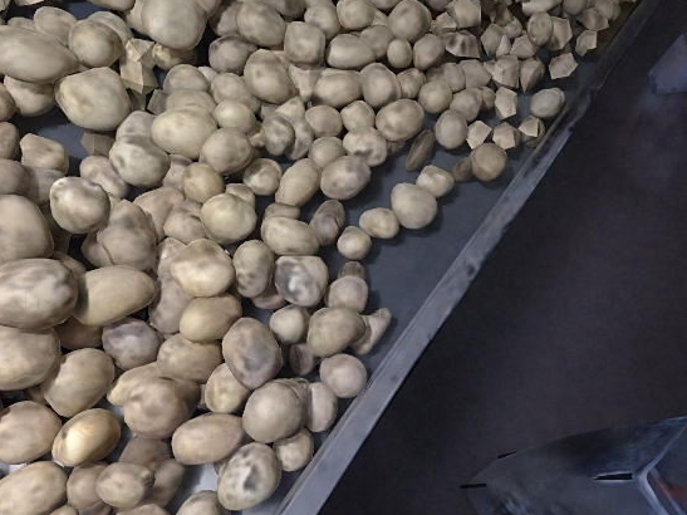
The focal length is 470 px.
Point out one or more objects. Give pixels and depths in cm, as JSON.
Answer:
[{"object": "beige potato", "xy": [11, 220], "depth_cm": 37.8}]

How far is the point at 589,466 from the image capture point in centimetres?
74.5

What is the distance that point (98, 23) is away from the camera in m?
0.534

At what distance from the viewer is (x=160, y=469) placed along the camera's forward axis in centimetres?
39.4

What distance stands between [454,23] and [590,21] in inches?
12.06

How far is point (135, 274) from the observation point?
0.415 metres

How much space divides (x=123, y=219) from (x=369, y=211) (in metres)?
0.241

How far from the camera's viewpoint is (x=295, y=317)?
0.441 meters

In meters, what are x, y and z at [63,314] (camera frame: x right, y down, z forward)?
(-0.198, 0.044, 0.375)

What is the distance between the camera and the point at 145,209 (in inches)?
17.99

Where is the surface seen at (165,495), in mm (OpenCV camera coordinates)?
(-140, 194, 391)

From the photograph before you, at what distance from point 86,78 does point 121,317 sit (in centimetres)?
22.9

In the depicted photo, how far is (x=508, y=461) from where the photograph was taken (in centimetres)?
109.4

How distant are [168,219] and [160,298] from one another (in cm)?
7.5

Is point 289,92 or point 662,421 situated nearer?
point 289,92

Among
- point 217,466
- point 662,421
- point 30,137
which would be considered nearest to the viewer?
point 217,466

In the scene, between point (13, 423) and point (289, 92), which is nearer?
point (13, 423)

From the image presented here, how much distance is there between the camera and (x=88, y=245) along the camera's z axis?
1.494 feet
